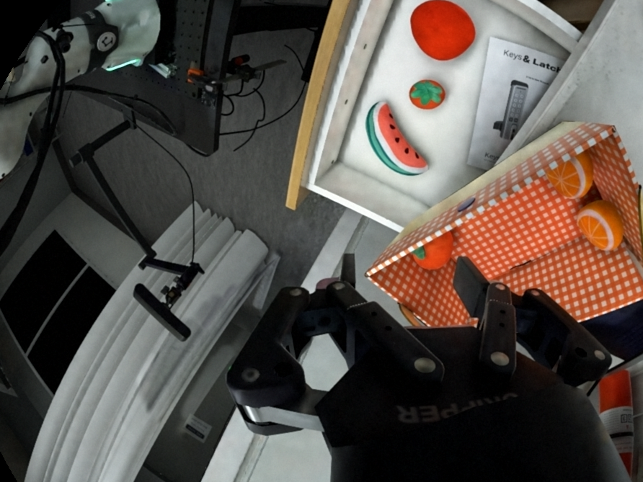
Is the watermelon plush toy at (405, 161) leftward or rightward of the gripper? Tell me briefly. Right, I think.
Is the red plush toy at (433, 19) leftward or rightward of the gripper? Tell me briefly. Right, I think.
Is point (344, 173) leftward or rightward of the gripper? Tell me briefly. Left, I think.
Is the orange slice toy at (600, 216) leftward or rightward of the gripper? Tell me briefly. Right, I think.
Is point (571, 127) leftward or rightward of the gripper? Tell me briefly. Right, I think.
Is point (479, 184) leftward or rightward of the gripper? Tell me briefly. Right, I think.
Is the watermelon plush toy at (405, 161) higher or lower than the gripper's aim point in the wrist camera, and by what distance? Answer in mm. Tell me briefly. Should be 46 mm up.
up/down in my cam frame to face point (571, 127)
Tell me briefly. The answer is up.
